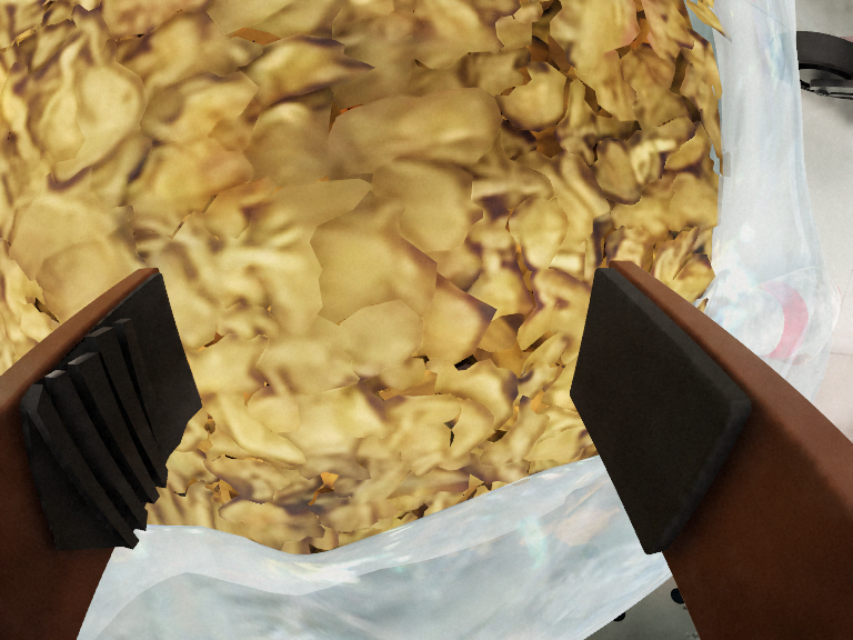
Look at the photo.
Determine the axial distance between the fingertips and the dried slice at (116, 88). (Unit: cm)
7.8
Side of the dried slice at (116, 88) with respect to the end effector: left or right?
left
Tell me whether the surface at (13, 77) or the surface at (554, 223) is closer to the end effector's fingertips.
surface at (554, 223)
Would you say the end effector should go up or down, in its camera view, to point directly at the dried slice at (116, 88)?
up
Is the surface at (548, 115) sitting left or right of the fingertips?
right
would 7 cm of forward travel leave the gripper short of the surface at (548, 115)
True or false?
True.
How far vertically does the surface at (548, 115) sit from the gripper's forward line, in the gripper's own frame? (Unit: cm)
up by 3.6
